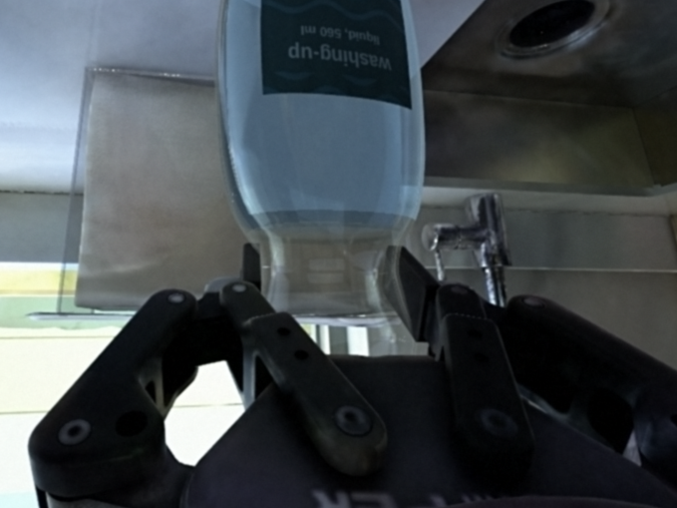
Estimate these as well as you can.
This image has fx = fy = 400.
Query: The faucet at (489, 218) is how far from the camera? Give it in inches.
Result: 25.9 in
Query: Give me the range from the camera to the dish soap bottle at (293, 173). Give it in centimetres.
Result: 13.5 cm
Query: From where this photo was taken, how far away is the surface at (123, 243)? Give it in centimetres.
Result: 24.0 cm
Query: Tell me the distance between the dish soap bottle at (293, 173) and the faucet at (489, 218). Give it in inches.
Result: 22.4 in
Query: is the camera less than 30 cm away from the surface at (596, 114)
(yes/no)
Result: No
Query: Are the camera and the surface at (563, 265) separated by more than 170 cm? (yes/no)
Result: No
